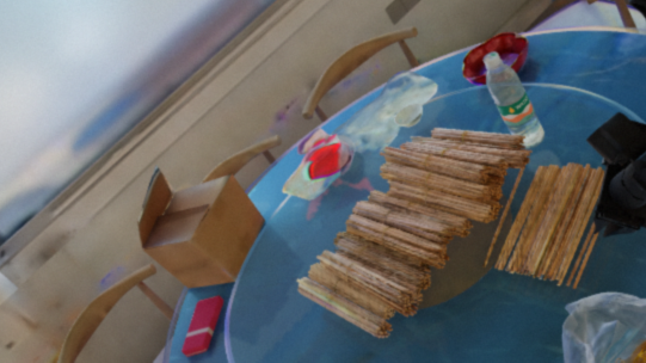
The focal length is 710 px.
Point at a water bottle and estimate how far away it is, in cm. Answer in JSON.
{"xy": [502, 90], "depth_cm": 143.5}
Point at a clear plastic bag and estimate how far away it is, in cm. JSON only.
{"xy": [591, 338], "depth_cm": 109.3}
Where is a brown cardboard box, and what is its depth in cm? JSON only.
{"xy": [210, 250], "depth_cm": 177.1}
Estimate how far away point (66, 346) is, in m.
2.13
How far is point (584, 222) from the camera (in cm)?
128.5
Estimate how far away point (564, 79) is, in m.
1.67
